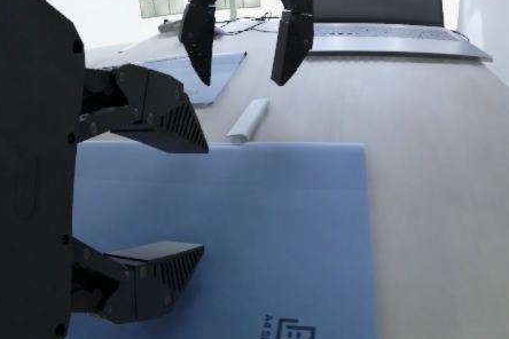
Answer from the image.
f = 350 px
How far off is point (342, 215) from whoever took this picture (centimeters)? Approx. 23 centimetres.
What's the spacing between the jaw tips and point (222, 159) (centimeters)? Approx. 9 centimetres.
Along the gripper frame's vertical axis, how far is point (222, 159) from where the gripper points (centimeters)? Shift 4 centimetres up.
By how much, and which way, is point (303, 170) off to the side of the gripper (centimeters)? 6 centimetres to the right.
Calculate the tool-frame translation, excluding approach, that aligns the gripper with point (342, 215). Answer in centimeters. 9 centimetres to the right, 1 centimetre down.
